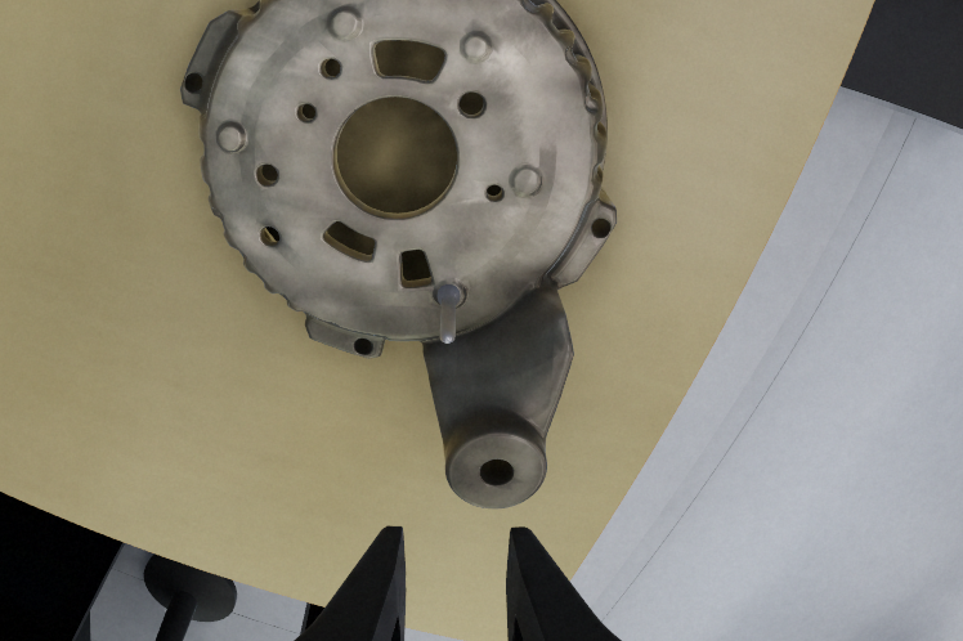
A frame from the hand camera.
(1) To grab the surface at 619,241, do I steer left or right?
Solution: right
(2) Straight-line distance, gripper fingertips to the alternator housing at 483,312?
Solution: 10.4 centimetres
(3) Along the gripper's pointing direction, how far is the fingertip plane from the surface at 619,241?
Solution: 14.5 centimetres
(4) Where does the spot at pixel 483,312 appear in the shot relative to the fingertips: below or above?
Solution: above
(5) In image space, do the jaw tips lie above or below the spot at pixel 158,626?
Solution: above
